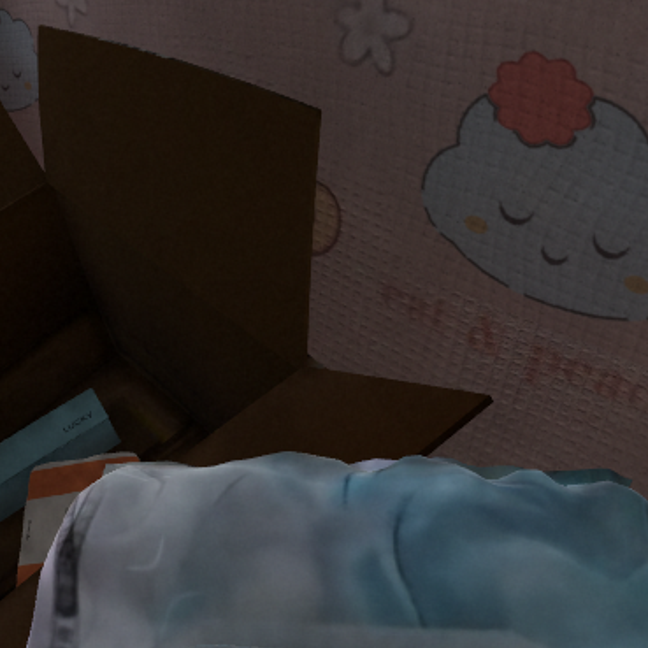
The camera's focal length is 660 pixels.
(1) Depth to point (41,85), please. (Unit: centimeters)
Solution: 41.6
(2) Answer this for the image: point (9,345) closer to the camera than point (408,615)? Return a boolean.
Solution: False
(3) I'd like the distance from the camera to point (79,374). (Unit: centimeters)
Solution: 57.4
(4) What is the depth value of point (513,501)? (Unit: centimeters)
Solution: 9.3
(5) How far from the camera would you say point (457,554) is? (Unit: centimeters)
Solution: 8.8
